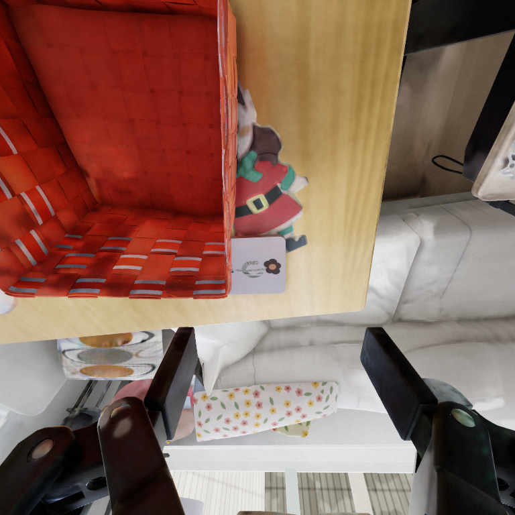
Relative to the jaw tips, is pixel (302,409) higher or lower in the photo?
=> lower
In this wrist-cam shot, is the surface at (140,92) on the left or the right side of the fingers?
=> left
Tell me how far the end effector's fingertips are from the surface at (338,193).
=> 111 mm
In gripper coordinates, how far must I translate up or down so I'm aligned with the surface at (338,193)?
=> up 61 mm
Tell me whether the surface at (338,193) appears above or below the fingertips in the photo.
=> above
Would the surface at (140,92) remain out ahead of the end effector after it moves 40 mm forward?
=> yes
